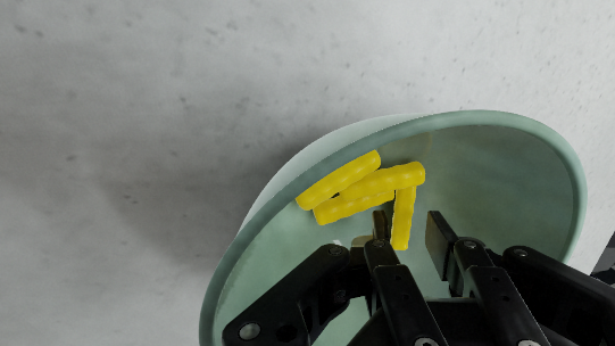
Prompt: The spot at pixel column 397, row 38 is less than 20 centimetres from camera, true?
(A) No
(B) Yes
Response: (B) Yes

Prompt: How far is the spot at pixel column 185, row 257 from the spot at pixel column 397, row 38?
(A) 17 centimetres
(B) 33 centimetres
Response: (A) 17 centimetres

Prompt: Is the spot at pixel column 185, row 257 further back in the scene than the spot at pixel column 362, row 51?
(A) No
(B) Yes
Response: (B) Yes

